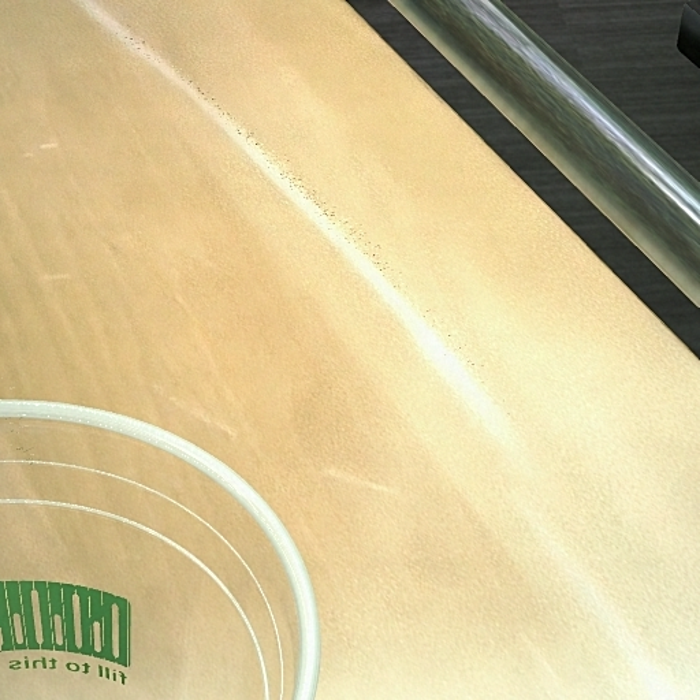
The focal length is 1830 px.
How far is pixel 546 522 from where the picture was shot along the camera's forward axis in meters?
0.407

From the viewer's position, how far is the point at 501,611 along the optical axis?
38.8 centimetres

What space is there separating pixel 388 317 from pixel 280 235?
4.3cm

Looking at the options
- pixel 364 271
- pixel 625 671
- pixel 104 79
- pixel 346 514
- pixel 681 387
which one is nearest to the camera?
pixel 625 671

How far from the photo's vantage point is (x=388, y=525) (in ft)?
1.331

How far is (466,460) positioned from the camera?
0.421 meters

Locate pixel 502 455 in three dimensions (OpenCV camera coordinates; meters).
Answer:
(0.035, 0.024, 0.422)

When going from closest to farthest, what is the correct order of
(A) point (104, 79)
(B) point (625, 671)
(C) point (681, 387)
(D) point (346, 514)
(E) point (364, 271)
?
(B) point (625, 671), (D) point (346, 514), (C) point (681, 387), (E) point (364, 271), (A) point (104, 79)

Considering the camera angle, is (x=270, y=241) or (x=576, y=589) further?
(x=270, y=241)

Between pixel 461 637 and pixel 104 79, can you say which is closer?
pixel 461 637

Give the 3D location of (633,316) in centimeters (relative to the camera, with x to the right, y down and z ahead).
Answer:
(7.1, -0.8, 45.9)

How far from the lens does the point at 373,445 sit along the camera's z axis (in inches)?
16.70

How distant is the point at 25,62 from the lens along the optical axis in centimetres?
54.0

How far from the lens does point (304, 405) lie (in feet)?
1.423

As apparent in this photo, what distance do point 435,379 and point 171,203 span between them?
0.316 ft

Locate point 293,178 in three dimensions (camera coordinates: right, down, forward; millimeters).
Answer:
(-15, -47, 499)

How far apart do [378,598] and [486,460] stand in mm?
48

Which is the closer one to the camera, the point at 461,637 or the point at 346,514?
the point at 461,637

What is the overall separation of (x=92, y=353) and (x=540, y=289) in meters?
0.114

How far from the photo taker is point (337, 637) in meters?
0.382

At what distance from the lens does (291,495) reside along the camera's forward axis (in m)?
0.412

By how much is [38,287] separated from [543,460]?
13.7 centimetres

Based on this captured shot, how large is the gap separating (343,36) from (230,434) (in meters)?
0.171
